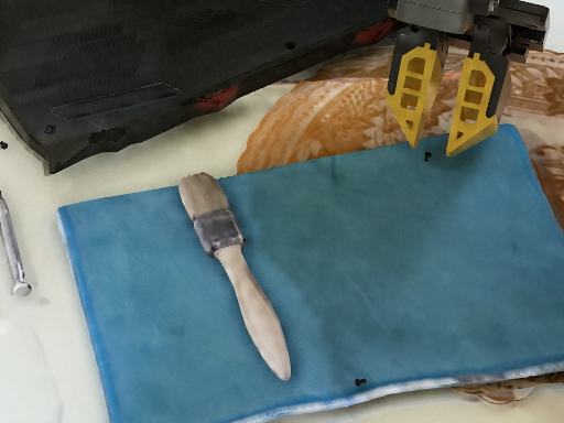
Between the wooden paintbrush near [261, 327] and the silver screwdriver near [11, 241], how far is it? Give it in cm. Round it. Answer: 17 cm
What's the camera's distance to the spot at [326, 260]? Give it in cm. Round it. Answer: 102 cm
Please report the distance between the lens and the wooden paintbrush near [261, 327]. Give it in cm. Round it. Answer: 98 cm
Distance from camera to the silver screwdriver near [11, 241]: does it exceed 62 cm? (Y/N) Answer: Y
